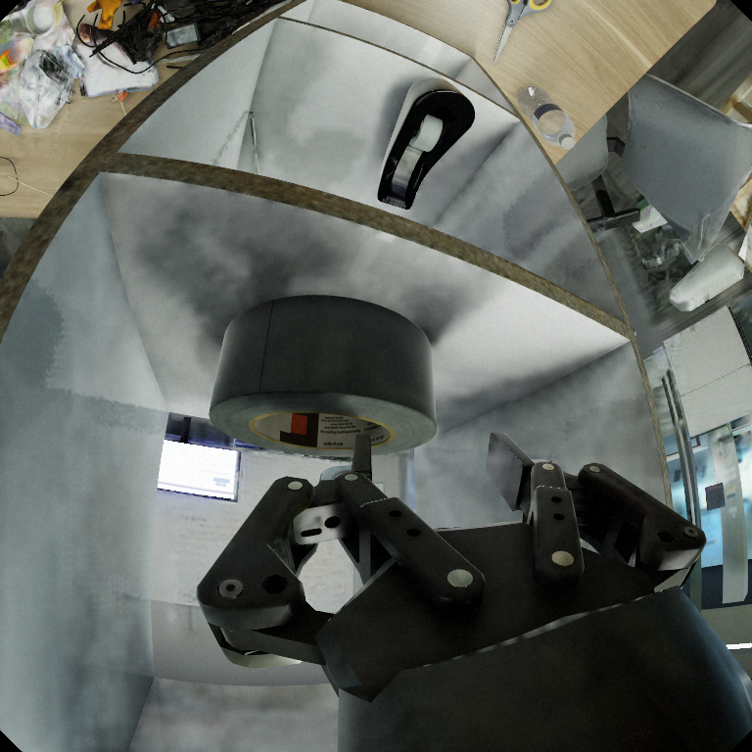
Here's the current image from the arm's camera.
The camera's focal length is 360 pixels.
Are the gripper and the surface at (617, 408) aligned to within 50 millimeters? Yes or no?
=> No.
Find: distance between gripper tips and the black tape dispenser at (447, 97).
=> 299 millimeters.
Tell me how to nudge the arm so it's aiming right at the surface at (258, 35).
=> 121 millimeters to the left; 309 millimeters up.
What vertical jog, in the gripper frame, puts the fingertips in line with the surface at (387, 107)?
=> 284 millimeters up.
